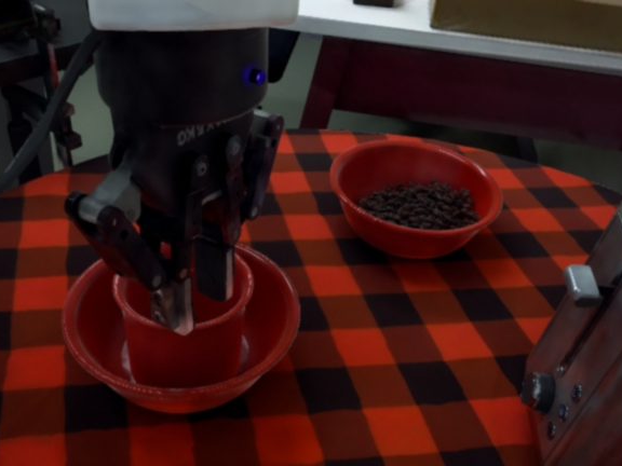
Q1. How far away from the viewer does the point at [100, 320] sit? Use cm. Tell me briefly.
A1. In this image, the depth of the point at [100, 320] is roughly 49.6 cm.

Q2. So how far away from us is the red bowl near [418, 158] in this picture? Use cm. Tell me briefly.
A2. The red bowl near [418, 158] appears at a camera distance of 70.1 cm.

Q3. Can you tell how far the point at [197, 100] is from the camera? Use cm. Tell me briefly.
A3. The z-distance from the camera to the point at [197, 100] is 27.0 cm.

